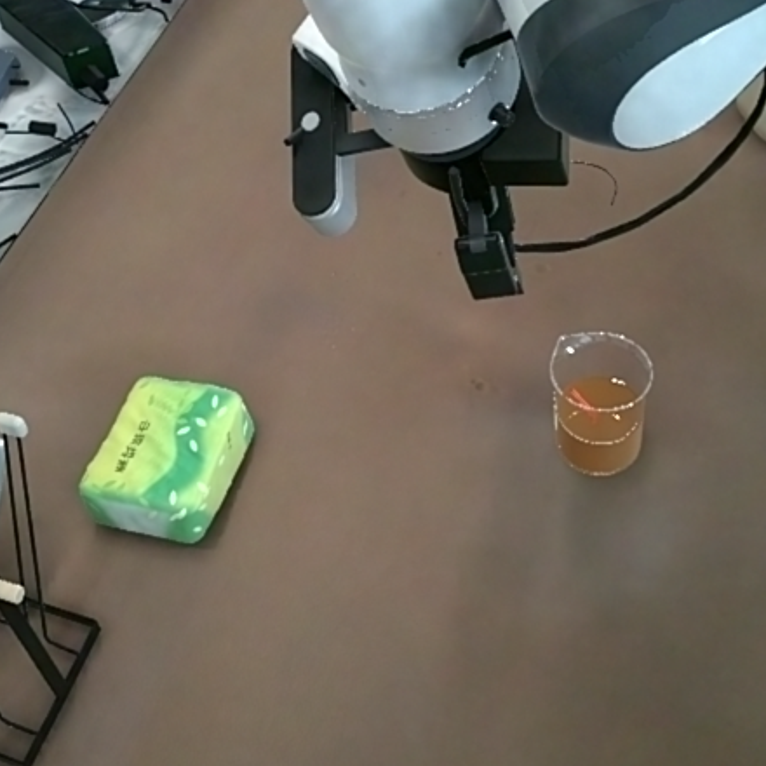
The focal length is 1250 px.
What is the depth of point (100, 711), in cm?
96.0
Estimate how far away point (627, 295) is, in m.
1.15
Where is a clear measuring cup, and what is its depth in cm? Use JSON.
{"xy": [622, 399], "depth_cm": 101.6}
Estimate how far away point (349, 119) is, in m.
0.74
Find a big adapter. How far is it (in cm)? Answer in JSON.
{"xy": [84, 67], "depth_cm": 147.9}
